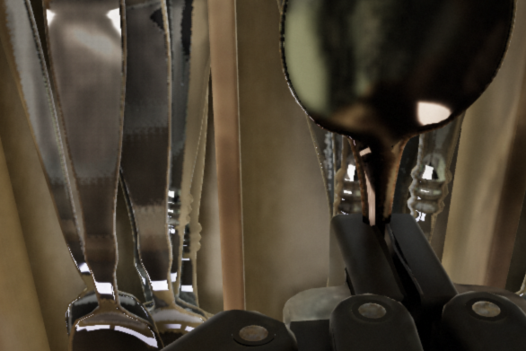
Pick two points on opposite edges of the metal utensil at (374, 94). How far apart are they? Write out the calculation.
Physical size ≈ 3.4 cm
Edge pixels: (291, 94), (482, 94)
Apparent size = 482 - 291 = 191 px
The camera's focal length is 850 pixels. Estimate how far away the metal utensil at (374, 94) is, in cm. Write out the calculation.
Depth = focal length * physical size / apparent size = 850 * 3.4 / 191 = 15.1 cm
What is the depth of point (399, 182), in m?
0.24
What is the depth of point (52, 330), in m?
0.29
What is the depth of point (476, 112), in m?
0.22
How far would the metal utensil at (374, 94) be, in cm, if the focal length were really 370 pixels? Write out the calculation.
Depth = focal length * physical size / apparent size = 370 * 3.4 / 191 = 6.6 cm
